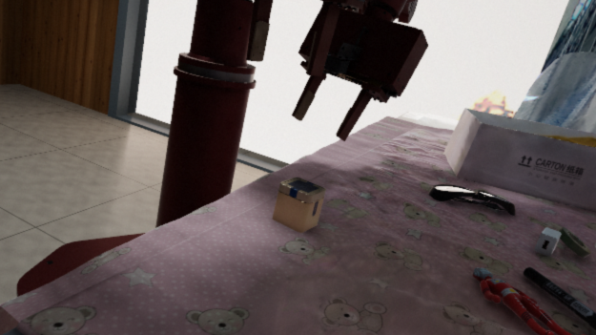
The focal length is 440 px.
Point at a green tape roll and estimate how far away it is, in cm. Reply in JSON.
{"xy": [565, 238], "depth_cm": 64.7}
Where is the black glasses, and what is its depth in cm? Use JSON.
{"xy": [444, 193], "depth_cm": 77.9}
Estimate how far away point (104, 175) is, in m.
2.08
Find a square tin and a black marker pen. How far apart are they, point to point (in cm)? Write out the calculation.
Square tin: at (299, 217), depth: about 55.5 cm
Black marker pen: at (575, 307), depth: about 47.3 cm
Offset in the image plane: about 29.3 cm
Depth offset = 55.5 - 47.3 = 8.2 cm
Distance = sqrt(offset in the image plane^2 + depth offset^2) = sqrt(29.3^2 + 8.2^2) = 30.4 cm
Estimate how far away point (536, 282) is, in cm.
53.0
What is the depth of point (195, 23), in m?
0.73
